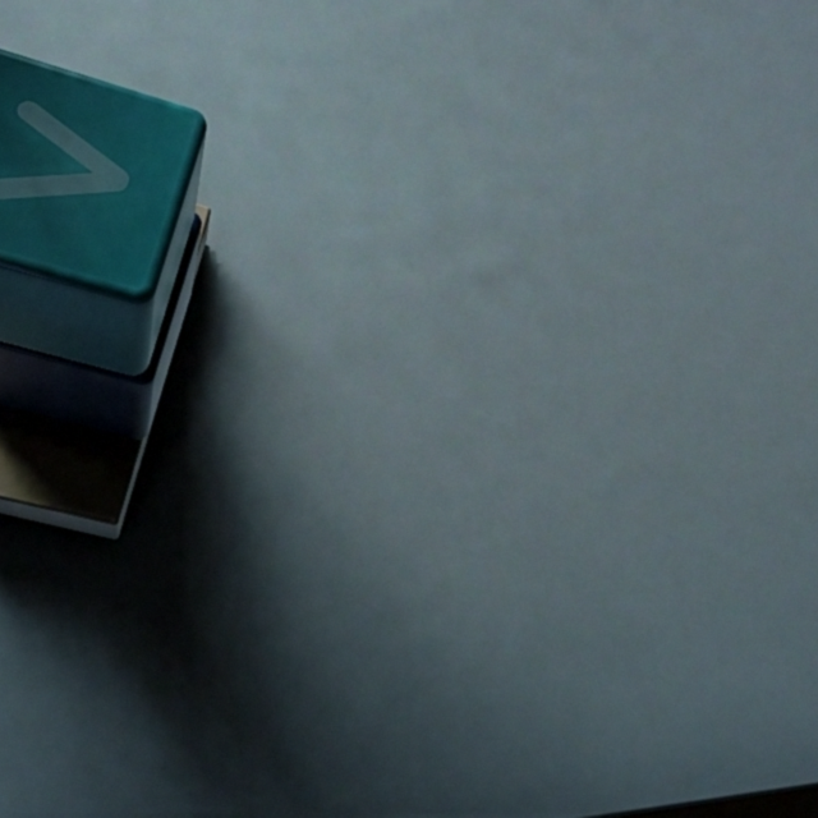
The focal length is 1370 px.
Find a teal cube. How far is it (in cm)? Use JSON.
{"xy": [31, 147], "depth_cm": 17.2}
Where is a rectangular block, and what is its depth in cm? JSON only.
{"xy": [1, 476], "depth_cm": 21.6}
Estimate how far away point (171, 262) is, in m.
0.19
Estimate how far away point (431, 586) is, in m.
0.25
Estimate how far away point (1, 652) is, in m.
0.22
